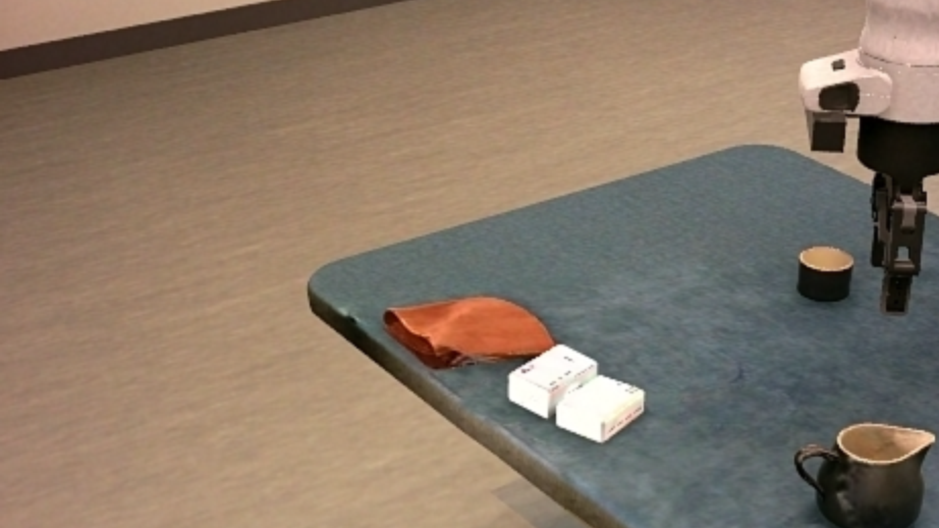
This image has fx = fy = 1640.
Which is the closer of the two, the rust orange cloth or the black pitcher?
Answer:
black pitcher
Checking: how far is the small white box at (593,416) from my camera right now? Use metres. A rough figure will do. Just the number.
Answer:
1.5
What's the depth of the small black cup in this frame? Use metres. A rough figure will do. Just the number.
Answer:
1.7
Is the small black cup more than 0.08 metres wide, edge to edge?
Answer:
no
